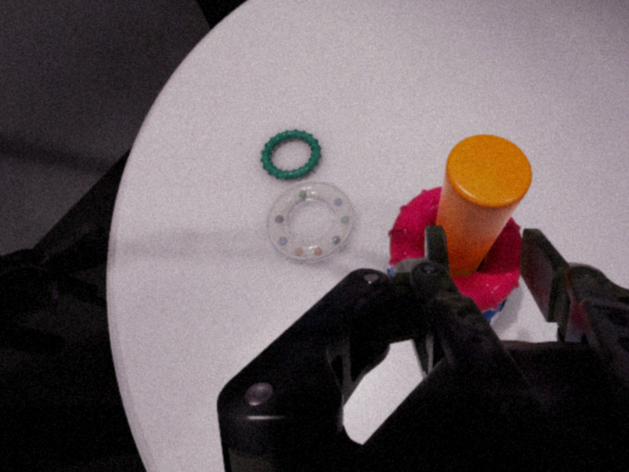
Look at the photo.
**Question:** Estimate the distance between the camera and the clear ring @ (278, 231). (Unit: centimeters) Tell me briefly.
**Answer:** Looks like 36.0 cm.

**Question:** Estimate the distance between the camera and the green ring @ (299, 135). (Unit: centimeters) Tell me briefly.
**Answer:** Looks like 41.3 cm.

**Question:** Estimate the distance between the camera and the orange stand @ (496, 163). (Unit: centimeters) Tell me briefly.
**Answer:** Looks like 15.8 cm.

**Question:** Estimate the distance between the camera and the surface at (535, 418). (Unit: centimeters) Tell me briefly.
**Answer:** Looks like 6.2 cm.

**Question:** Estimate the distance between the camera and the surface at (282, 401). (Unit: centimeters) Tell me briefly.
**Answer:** Looks like 8.0 cm.

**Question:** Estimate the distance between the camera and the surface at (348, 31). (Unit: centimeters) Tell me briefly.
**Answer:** Looks like 47.8 cm.

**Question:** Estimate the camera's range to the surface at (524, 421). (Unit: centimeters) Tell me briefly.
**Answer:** Maybe 6.2 cm.

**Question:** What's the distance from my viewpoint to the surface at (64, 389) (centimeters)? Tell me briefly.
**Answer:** About 154.1 cm.

